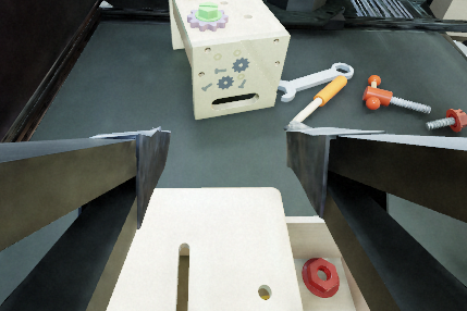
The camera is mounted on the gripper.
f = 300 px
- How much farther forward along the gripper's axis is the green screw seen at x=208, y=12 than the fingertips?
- Approx. 11.7 inches.
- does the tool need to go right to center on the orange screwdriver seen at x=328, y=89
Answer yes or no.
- Yes.
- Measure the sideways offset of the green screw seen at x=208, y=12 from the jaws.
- 0.5 inches to the left.
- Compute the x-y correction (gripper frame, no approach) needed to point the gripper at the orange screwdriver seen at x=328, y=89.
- 6.8 inches to the right, then 3.5 inches down.
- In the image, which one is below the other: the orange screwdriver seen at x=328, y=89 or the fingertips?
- The fingertips.
